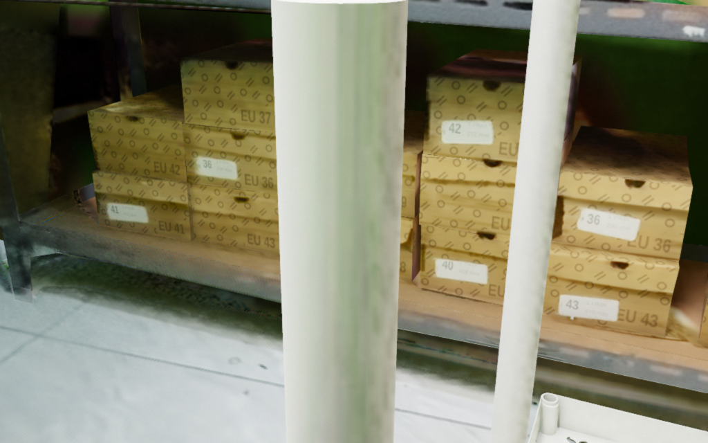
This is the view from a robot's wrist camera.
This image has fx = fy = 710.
range to the cream plastic pole @ x=525, y=294 - 26.6 centimeters
the shoe box @ x=618, y=206 range from camera - 85.4 centimeters
foreground pick, the spot at x=204, y=54 vs the spot at x=561, y=262 - the spot at x=561, y=262
larger camera distance the spot at x=316, y=235 or the spot at x=417, y=253 - the spot at x=417, y=253
the shoe box @ x=618, y=206 to the cream plastic pole @ x=525, y=294 straight line - 64.2 centimeters
camera depth of the spot at x=594, y=305 - 89.3 centimeters
lens-to-spot at x=523, y=293 distance - 26.6 centimeters
